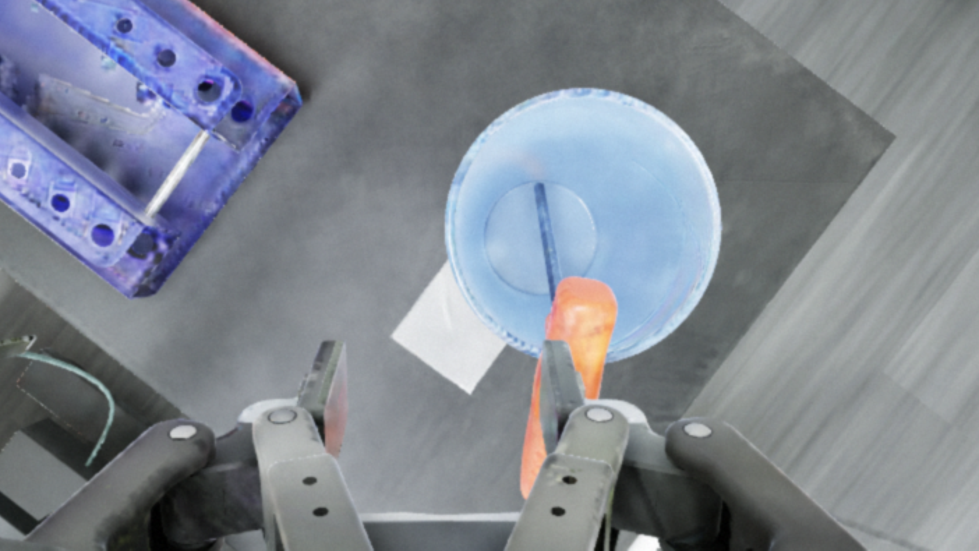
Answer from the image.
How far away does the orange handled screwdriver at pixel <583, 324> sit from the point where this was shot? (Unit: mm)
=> 243 millimetres
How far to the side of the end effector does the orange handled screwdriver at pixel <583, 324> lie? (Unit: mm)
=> 40 millimetres to the right
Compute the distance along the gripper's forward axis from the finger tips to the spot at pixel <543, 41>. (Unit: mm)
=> 230 millimetres
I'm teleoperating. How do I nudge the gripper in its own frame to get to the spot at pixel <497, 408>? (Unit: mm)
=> 25 millimetres to the right; 104 millimetres down; 171 millimetres forward
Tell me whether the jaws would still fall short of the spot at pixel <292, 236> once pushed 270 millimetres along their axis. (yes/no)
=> no
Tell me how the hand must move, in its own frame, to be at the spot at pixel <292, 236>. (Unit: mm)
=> 75 millimetres to the left; 26 millimetres down; 200 millimetres forward
